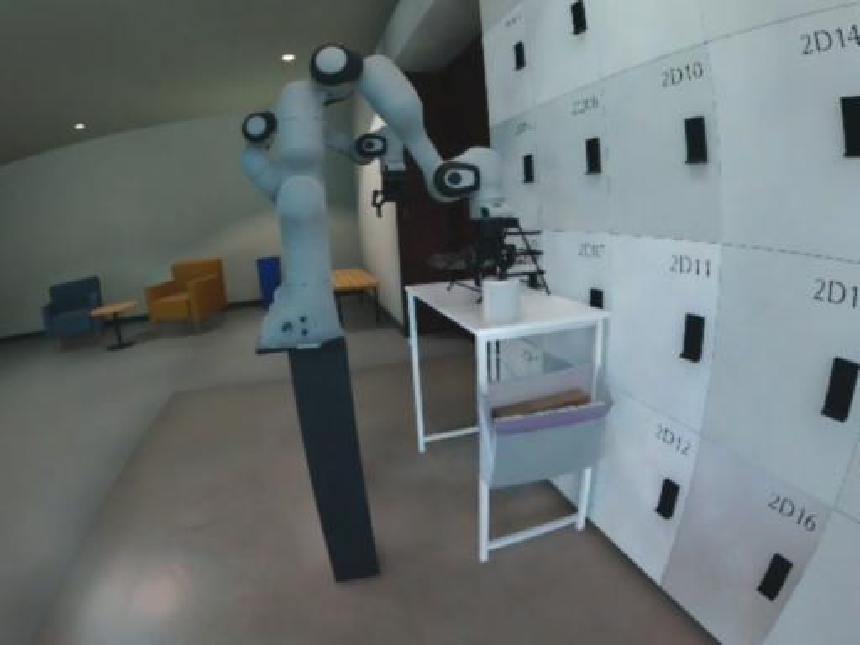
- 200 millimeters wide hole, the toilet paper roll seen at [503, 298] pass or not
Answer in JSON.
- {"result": true}
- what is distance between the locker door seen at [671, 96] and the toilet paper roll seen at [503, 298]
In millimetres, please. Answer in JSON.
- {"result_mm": 643}
